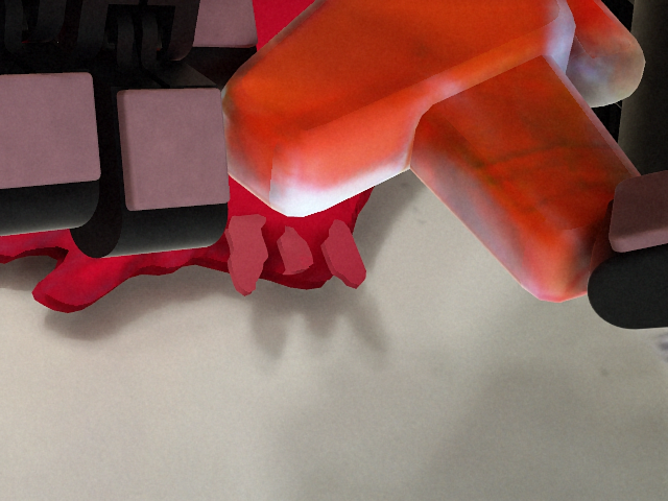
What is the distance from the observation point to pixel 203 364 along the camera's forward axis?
47.1cm

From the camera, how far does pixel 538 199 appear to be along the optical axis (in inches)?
14.19

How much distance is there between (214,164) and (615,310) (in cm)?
7.6

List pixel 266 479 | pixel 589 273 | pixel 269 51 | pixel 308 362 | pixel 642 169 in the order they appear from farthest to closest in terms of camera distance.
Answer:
pixel 642 169, pixel 308 362, pixel 266 479, pixel 269 51, pixel 589 273

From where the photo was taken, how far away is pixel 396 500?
0.437 meters

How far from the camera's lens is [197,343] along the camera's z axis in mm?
477

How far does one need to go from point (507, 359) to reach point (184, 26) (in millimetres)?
152

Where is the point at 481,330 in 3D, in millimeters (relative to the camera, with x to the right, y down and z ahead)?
(36, 20, 481)

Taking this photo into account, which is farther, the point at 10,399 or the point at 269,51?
the point at 10,399

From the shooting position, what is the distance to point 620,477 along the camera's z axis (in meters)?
0.443

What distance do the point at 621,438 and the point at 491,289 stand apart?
5.9 cm

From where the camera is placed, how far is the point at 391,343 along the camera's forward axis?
47.7 cm

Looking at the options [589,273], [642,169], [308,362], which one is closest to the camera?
[589,273]

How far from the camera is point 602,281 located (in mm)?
344

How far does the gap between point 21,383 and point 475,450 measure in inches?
4.29

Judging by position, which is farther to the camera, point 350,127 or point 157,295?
point 157,295

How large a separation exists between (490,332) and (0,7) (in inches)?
7.61

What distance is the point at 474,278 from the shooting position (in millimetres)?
496

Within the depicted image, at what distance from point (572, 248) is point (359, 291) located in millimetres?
143

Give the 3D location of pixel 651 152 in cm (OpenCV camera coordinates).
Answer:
(10.0, -3.1, 61.4)

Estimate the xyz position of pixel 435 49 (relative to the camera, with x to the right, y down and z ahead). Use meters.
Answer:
(0.020, -0.040, 0.389)

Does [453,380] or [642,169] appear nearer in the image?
[453,380]

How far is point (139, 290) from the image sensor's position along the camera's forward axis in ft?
1.614
